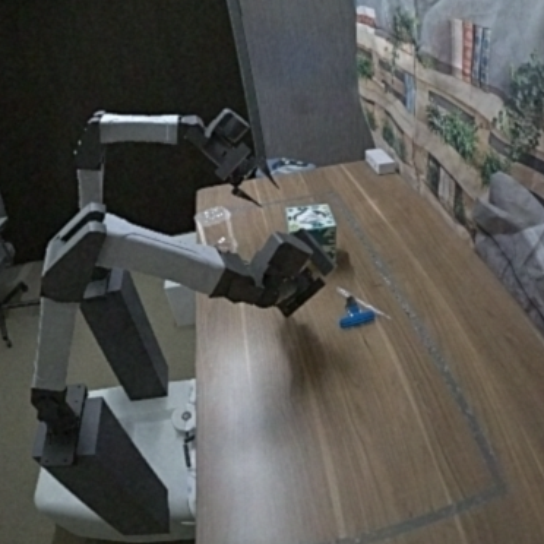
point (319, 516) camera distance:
53 cm
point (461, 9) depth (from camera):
69 cm
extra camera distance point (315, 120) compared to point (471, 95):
179 cm
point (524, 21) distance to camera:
53 cm
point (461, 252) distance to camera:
98 cm
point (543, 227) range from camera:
71 cm
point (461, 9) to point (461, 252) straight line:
59 cm
